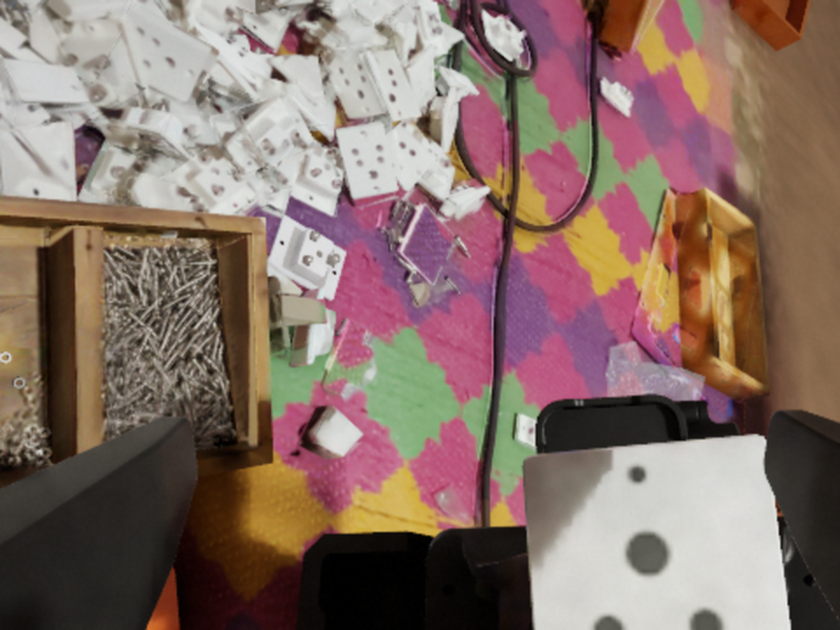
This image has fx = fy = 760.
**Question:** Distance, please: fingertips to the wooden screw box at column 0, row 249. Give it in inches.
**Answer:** 14.6

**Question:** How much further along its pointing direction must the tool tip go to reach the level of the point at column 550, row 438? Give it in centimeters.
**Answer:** 12.2

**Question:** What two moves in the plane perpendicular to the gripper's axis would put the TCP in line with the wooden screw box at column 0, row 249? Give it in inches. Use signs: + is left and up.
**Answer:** [8.9, -1.6]

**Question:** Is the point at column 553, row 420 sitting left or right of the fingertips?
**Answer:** right

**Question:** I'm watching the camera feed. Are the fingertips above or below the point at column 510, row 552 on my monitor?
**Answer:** above

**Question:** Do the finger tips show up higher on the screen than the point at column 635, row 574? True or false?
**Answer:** true

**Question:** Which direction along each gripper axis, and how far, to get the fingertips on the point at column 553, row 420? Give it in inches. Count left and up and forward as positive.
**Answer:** [-1.3, -2.3, 4.9]

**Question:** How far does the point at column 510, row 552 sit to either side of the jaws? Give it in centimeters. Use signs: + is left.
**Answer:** -1.3

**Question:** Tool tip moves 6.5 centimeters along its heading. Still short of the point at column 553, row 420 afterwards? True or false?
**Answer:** true

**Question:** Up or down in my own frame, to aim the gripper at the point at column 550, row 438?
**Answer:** down

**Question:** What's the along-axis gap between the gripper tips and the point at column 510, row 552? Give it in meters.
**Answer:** 0.069

